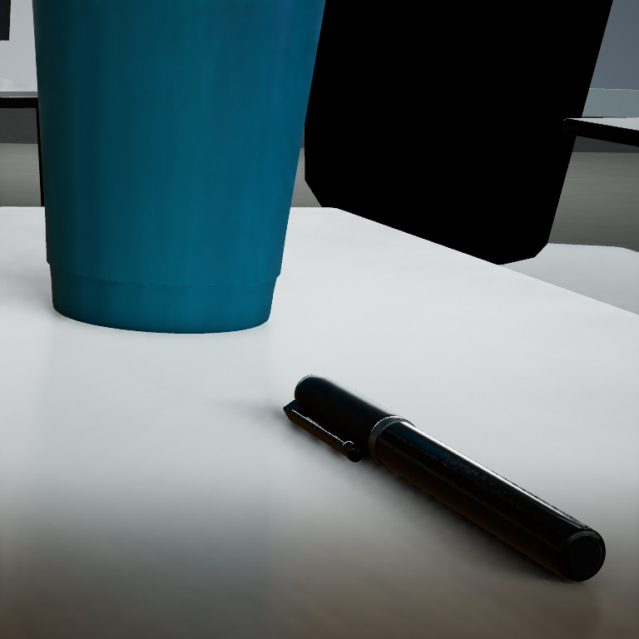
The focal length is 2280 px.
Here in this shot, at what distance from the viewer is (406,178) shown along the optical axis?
6.610ft

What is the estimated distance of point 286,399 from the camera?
57.8 centimetres

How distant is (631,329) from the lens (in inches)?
27.84

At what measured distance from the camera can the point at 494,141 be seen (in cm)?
192.0

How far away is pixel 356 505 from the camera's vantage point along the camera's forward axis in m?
0.48

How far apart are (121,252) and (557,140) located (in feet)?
4.08

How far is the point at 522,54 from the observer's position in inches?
74.24

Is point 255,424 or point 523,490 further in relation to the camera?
point 255,424

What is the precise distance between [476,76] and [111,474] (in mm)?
1470

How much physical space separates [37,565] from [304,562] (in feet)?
0.17

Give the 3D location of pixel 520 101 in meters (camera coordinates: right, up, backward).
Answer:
(0.167, 0.181, -1.892)

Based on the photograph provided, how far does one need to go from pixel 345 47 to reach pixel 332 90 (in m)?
0.04

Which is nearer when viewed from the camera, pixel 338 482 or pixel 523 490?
pixel 523 490

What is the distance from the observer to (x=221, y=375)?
23.66 inches

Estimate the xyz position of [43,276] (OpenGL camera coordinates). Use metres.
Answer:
(-0.089, 0.014, -0.731)

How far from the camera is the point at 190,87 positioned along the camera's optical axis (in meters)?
0.63

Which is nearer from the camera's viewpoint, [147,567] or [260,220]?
[147,567]
